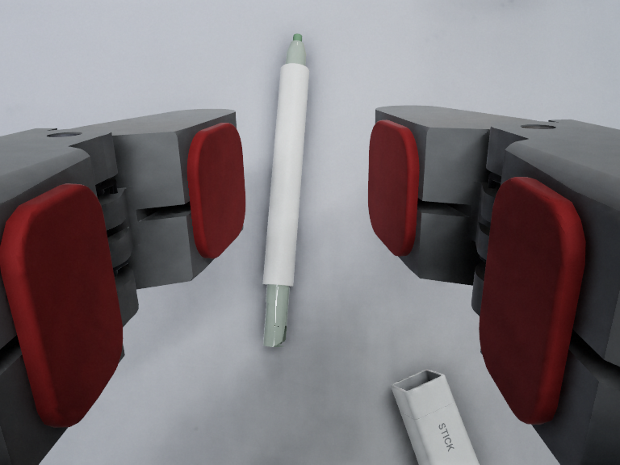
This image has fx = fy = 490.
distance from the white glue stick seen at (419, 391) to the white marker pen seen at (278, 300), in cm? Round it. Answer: 7 centimetres
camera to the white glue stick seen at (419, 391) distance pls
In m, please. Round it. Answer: 0.19 metres
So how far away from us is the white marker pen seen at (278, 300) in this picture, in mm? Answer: 193 millimetres
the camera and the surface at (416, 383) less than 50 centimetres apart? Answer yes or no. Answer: yes
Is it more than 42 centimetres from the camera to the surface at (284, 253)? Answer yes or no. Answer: no
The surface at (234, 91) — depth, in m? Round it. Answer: 0.21 metres
